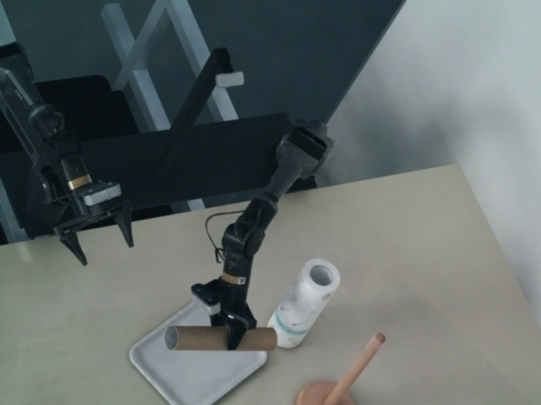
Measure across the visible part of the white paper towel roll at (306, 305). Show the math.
Actual size ≈ 8.1 cm
Endpoints: (286, 292), (319, 314)
Size in the image = sqrt((319 - 286)^2 + (314 - 292)^2) = 40 px
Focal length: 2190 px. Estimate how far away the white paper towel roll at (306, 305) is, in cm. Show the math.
Depth = focal length * actual size / size in the image = 2190 * 8.1 / 40 = 443.5 cm
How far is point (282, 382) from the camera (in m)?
4.58
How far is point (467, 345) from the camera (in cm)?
481.9
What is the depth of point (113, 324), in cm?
450.0
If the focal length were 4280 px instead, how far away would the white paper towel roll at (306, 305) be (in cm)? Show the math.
Depth = focal length * actual size / size in the image = 4280 * 8.1 / 40 = 866.7 cm
